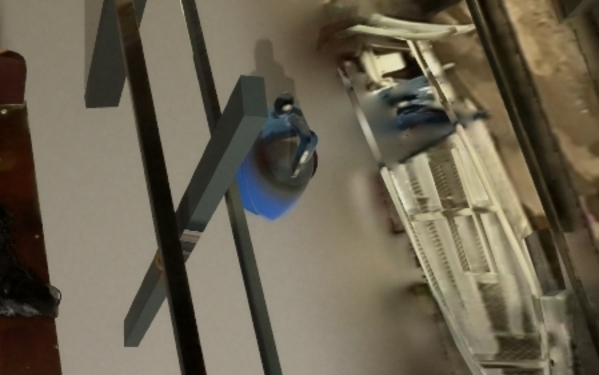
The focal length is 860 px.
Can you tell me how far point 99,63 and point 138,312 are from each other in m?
0.741

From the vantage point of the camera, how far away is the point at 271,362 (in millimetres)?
1564

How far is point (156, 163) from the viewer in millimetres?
1745

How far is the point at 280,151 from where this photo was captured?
2.365 meters

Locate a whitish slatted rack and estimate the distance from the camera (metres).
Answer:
(420,254), 2.699 metres

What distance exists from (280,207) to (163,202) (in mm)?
803

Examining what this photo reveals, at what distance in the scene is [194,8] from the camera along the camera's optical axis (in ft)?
6.127

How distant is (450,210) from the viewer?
2.811 meters

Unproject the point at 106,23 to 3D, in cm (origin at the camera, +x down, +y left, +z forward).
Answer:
(-43.4, 51.2, 224.2)

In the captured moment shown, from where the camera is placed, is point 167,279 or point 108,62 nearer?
point 167,279

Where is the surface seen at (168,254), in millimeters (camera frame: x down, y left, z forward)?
(131, 256, 1667)

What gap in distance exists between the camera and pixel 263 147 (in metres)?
2.364

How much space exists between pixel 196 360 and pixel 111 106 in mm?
1246

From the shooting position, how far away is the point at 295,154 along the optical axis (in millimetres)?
2304

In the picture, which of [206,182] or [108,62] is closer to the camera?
[206,182]

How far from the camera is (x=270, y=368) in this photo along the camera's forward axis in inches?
61.45

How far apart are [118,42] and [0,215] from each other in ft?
2.843

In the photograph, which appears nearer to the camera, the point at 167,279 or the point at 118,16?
the point at 167,279
